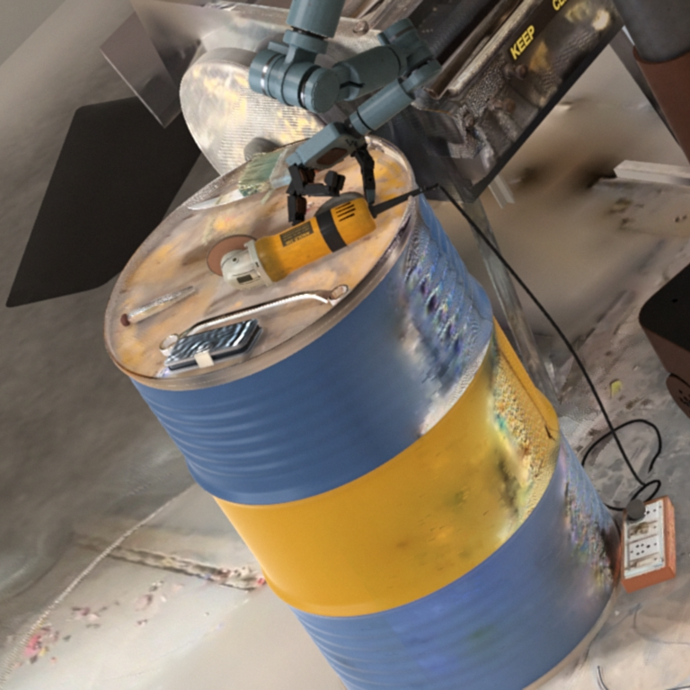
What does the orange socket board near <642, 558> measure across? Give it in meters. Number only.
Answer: 0.10
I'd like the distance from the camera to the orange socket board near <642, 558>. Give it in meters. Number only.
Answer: 4.77
